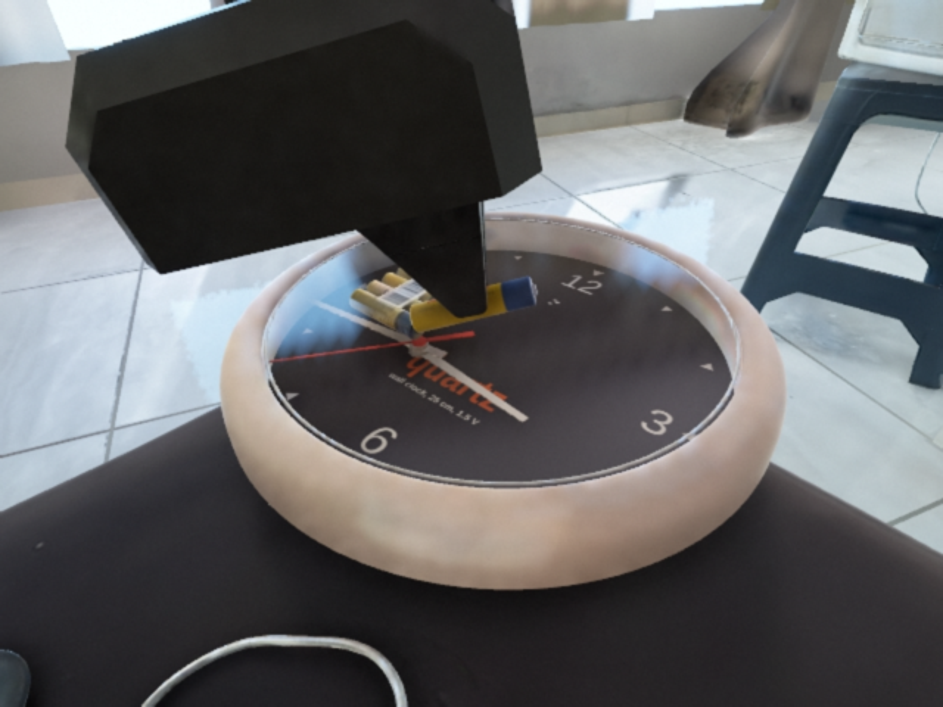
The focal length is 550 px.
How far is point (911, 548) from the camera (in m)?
0.206
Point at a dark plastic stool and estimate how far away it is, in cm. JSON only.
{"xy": [883, 87], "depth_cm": 84.8}
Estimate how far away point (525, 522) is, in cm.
16.2
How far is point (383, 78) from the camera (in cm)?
6.3
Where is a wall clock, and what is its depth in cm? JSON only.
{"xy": [526, 489], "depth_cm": 16.9}
